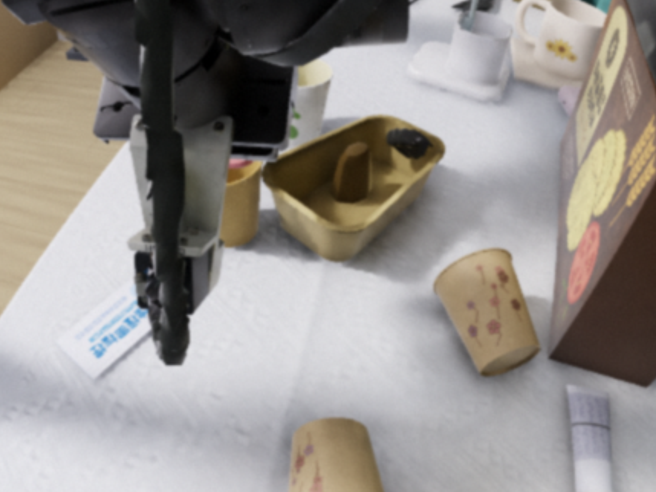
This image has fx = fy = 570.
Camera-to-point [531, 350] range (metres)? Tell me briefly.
About 0.421m.
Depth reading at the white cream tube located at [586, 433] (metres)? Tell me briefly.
0.385m from the camera.
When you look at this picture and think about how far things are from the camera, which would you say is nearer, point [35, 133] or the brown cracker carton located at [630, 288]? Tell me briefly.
The brown cracker carton located at [630, 288], it seems.
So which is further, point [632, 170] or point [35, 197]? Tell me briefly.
Point [35, 197] is more distant.
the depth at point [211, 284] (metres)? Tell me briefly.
0.286m from the camera.
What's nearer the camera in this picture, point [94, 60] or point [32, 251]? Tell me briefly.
Point [94, 60] is nearer the lens.
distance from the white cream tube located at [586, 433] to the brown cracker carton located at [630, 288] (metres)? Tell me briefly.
That's roughly 0.114m.
